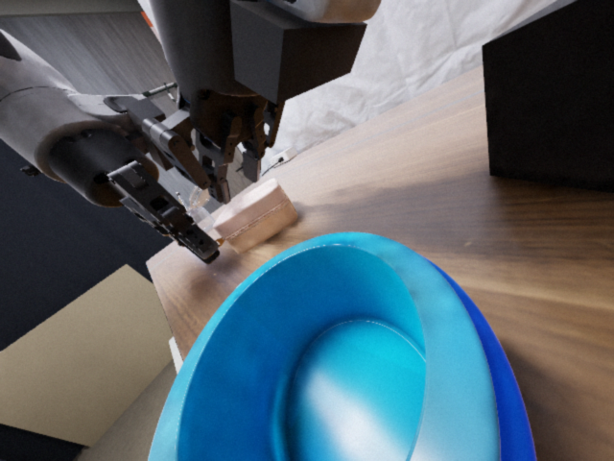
Q: I'd like the distance from the camera to the pink square box at pixel (247, 216). Measure in cm. Digits only.
A: 22
Q: I'd like the distance from the camera to the white power strip box at pixel (293, 154). Measure in cm. Digits only.
A: 87
Q: I'd like the distance from the camera to the point at (550, 191). Measure in cm. Digits only.
A: 10
Q: I'd like the distance from the camera to the point at (365, 199). Measure in cm. Digits only.
A: 20
Q: I'd like the distance from the camera to the point at (450, 43). Measure in cm. Digits only.
A: 43
